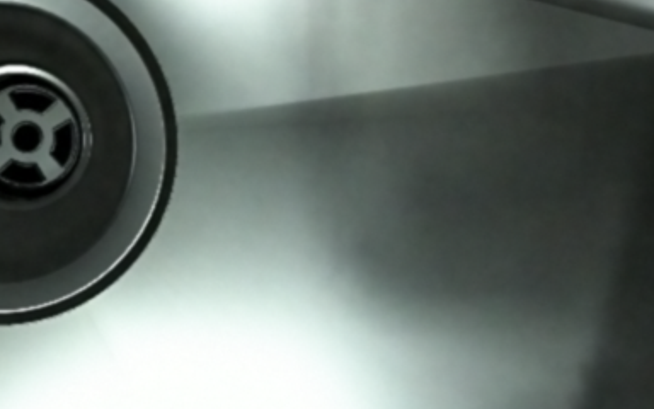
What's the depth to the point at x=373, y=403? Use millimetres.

415

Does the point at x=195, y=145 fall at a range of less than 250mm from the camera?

No

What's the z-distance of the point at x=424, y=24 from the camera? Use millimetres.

402

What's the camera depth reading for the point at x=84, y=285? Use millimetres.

417

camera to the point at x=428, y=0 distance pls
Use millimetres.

400

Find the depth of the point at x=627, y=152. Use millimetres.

405

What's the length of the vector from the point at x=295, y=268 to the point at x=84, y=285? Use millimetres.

70

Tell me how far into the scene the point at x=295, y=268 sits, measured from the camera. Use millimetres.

413

